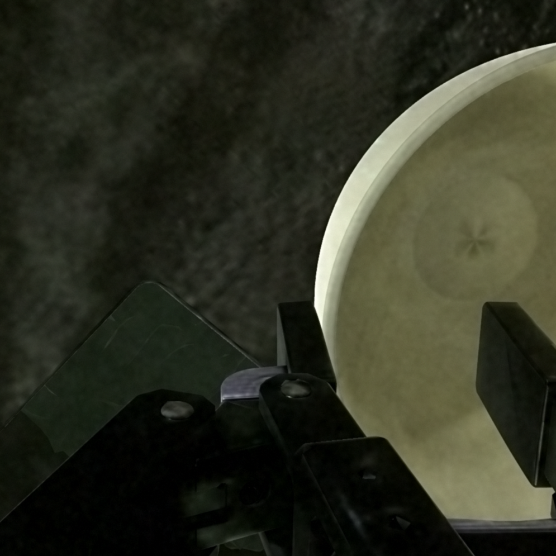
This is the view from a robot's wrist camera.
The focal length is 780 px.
Which is farther from the spot the photo was taken from, pixel <540, 406> or pixel <289, 174>?
pixel <289, 174>
From the camera, how far is pixel <223, 166>, in cm?
about 25.8 cm
Order pixel <41, 225> and pixel <526, 462> by distance to the camera: which is closest?
pixel <526, 462>
what depth is pixel <132, 285> at
Use cm.
about 26.6 cm
Compute the depth of pixel <548, 502> in camera coordinates. Use cm.
about 25.4 cm
Tell me how far it is between pixel <540, 406> and pixel <289, 174>. Use cm.
about 14.8 cm
Please estimate how far pixel <132, 285> lies from pixel <41, 225>. Use cm.
about 3.6 cm
